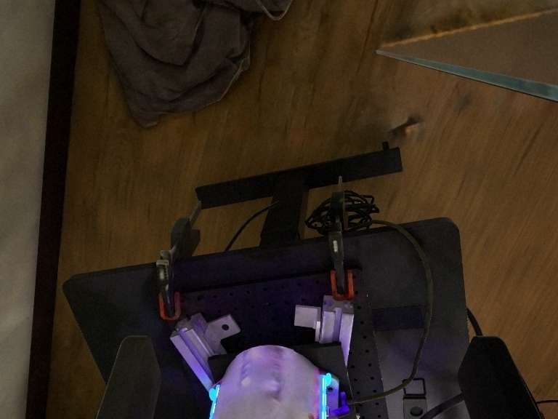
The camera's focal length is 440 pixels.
From the look of it, point x=295, y=102 is 1.27 meters from the camera.
From where the picture was taken, the loose cord seen at x=429, y=308 is about 0.58 meters away.
Seen from the camera, point x=51, y=108 lies at a depth of 1.24 meters.
The glass shower door seen at x=480, y=52 lies at roughly 0.55 meters from the camera.
Between point x=43, y=227 and point x=347, y=7, the one that comes first in depth is point x=347, y=7.
The distance of point x=541, y=103 from the loose cord seen at x=429, y=308 is about 0.92 meters.
Measured from the camera, point x=213, y=200 is 1.33 meters away.
Of the two, point x=541, y=103 and point x=87, y=169, the one nearest the camera is point x=541, y=103.
